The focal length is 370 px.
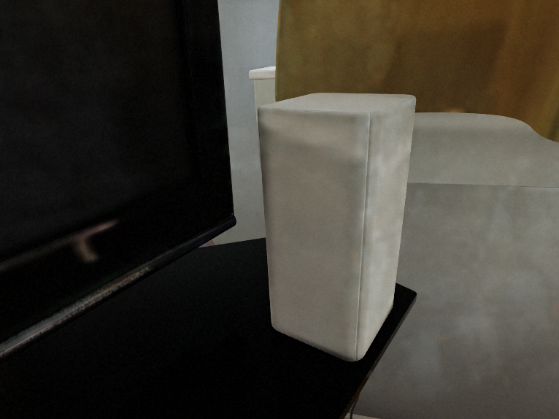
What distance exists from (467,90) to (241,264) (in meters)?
0.333

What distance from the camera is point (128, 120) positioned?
0.273 metres

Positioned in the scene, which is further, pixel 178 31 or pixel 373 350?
pixel 373 350

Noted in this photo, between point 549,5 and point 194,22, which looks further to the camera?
point 549,5

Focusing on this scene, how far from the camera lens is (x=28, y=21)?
208mm

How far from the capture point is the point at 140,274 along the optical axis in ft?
0.987

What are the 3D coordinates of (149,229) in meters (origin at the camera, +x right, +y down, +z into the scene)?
(-0.108, 0.017, 0.305)

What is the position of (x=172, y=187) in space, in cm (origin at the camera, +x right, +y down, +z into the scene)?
(-9.4, -1.9, 32.2)

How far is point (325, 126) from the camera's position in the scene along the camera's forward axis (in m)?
0.242

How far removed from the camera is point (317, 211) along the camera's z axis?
0.890 ft

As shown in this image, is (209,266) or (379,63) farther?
(209,266)

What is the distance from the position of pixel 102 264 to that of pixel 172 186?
0.087 metres

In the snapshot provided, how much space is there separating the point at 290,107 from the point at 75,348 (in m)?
0.297

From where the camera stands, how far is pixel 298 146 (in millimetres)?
260

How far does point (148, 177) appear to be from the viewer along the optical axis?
0.301m

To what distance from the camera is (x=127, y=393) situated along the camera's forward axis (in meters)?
0.297

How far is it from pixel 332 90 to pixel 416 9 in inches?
4.64

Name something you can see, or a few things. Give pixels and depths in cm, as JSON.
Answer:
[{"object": "white box", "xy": [317, 182], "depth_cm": 26.2}]
